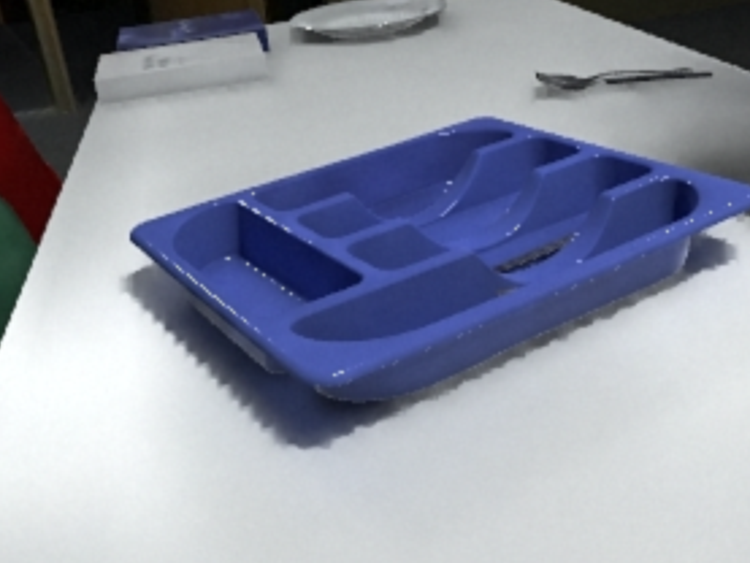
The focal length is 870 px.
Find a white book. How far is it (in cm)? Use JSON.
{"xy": [152, 66], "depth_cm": 121.0}
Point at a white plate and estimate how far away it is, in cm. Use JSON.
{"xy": [412, 6], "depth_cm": 148.3}
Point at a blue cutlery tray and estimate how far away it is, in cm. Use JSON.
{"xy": [301, 247], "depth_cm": 58.5}
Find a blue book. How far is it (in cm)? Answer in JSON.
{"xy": [131, 41], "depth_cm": 139.4}
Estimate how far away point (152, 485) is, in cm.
44.2
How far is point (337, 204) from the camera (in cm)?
63.6
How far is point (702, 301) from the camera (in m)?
0.534
